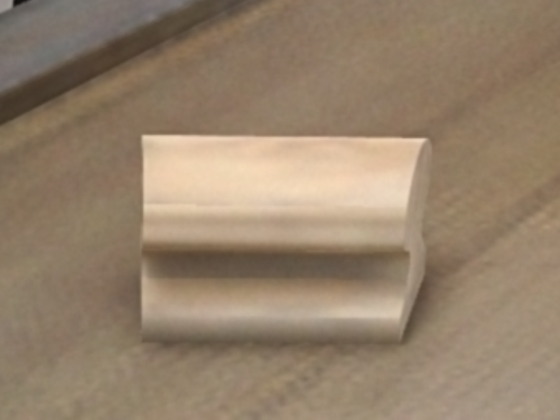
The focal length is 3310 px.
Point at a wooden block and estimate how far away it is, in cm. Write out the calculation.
Location: (233, 218)
Edges: (140, 238), (423, 240)
Apparent span = sqrt((423 - 140)^2 + (240 - 238)^2) = 283 px
Actual span: about 5.2 cm
Distance from the camera = focal length * actual span / apparent span = 3310 * 5.2 / 283 = 60.8 cm
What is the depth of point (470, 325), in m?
0.591
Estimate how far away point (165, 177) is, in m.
0.576
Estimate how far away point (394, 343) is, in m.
0.582
